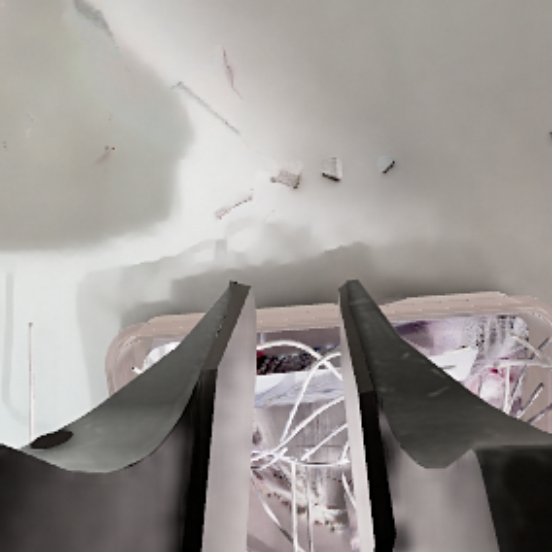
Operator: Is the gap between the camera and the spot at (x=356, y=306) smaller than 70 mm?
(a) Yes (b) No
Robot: b
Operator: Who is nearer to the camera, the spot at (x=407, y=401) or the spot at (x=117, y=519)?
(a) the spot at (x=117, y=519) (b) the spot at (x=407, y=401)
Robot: a
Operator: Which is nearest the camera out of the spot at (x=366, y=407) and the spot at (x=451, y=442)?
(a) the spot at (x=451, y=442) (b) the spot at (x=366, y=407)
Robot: a
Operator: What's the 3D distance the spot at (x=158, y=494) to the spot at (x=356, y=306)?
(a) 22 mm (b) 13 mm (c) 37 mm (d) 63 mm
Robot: d
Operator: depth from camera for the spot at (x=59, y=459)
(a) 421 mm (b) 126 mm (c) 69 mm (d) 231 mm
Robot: c
